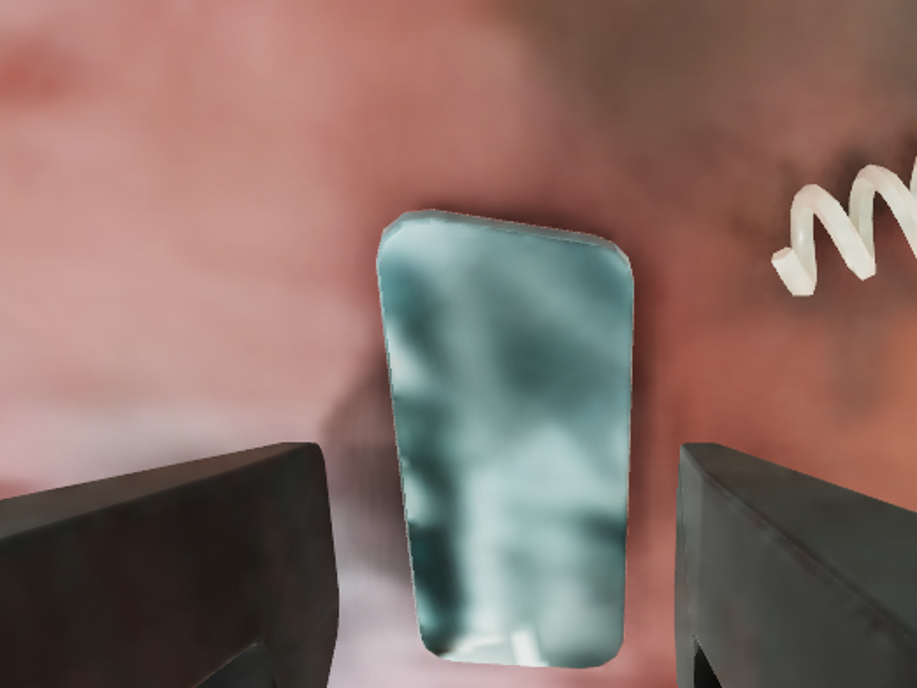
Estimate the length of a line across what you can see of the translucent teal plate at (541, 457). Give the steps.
Actual size ≈ 1.6 cm
Edge pixels: (395, 435), (630, 442)
Apparent size = √((630 - 395)² + (442 - 435)²) = 235 px
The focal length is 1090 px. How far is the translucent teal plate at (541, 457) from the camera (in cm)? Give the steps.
Distance = focal length · actual size / apparent size = 1090 · 1.6 / 235 = 7.4 cm
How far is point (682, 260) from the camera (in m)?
0.07
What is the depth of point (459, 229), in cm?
6.5
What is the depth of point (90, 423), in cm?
7.5
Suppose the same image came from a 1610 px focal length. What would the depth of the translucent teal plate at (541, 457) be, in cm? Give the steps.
Distance = focal length · actual size / apparent size = 1610 · 1.6 / 235 = 11.0 cm
